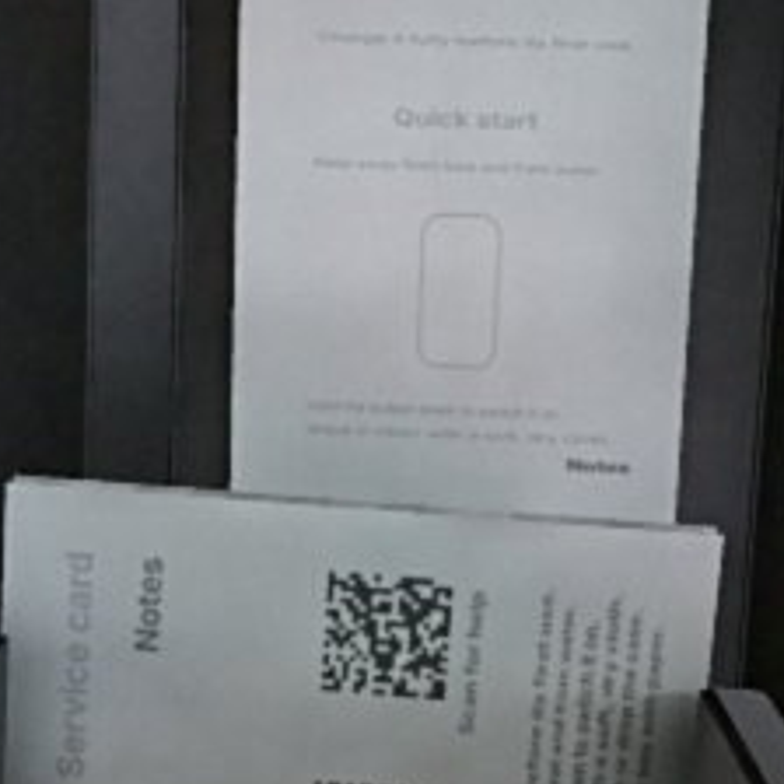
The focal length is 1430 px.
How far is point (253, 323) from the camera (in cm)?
22.4
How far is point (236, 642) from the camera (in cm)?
14.3
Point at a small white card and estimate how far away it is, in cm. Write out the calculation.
Location: (411, 726)
Edges: (7, 721), (688, 772)
Size in the image = sqrt((688 - 7)^2 + (772 - 721)^2) = 683 px
Actual size ≈ 6.9 cm
Distance from the camera = focal length * actual size / size in the image = 1430 * 6.9 / 683 = 14.4 cm
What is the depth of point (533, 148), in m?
0.22
